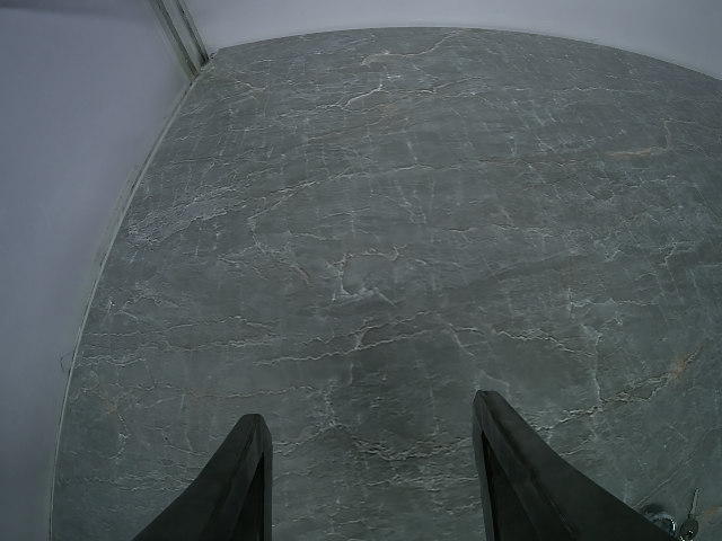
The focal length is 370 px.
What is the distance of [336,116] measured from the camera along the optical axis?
28.3cm

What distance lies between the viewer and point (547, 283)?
196mm

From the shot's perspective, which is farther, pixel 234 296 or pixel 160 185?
pixel 160 185

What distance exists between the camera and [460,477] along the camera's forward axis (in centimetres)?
15.8

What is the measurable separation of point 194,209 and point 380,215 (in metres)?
0.144

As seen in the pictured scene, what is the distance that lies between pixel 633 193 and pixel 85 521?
46.0 cm

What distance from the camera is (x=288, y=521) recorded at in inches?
6.23

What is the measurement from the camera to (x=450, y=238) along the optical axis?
218 millimetres

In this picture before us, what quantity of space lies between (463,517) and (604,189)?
9.07 inches

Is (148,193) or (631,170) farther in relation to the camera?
(148,193)

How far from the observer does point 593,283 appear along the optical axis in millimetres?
191

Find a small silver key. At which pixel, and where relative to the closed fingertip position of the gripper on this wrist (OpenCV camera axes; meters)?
(692, 514), offset (0.190, 0.098, 0.019)

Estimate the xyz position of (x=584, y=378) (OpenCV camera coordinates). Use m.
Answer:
(0.123, 0.059, 0.169)

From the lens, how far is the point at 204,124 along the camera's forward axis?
0.308 m

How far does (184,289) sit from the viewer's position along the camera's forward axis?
9.04 inches

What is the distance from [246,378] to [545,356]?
168 mm

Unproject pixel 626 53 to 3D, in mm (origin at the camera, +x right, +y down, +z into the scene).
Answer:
(309, -253, 294)

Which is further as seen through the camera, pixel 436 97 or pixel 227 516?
pixel 436 97
